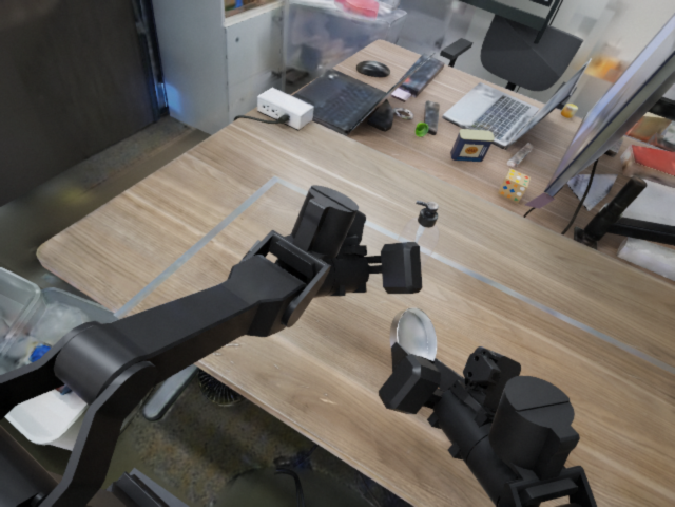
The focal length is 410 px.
How far are the dark blue tin at (467, 149) and the silver laptop at (507, 123) from each other?
0.31 m

What's the camera depth reading for the dark blue tin at (467, 149)?
1.19 m

Depth reading at the silver laptop at (507, 123)?
1.38 m

is the black laptop at (329, 92) behind pixel (517, 349) depth-wise
Yes or no?
yes

What distance separates the black remote control at (431, 113) from the black computer mouse at (385, 72)?
0.27 m

Which of the black computer mouse at (385, 72) or pixel (58, 104) is the shorter distance from the camera?
the black computer mouse at (385, 72)

How far off is the black remote control at (431, 113) from whoever took this picture?
1.33 m

Of pixel (224, 409) and pixel (114, 391), which sits deeper in the scene?
pixel (224, 409)

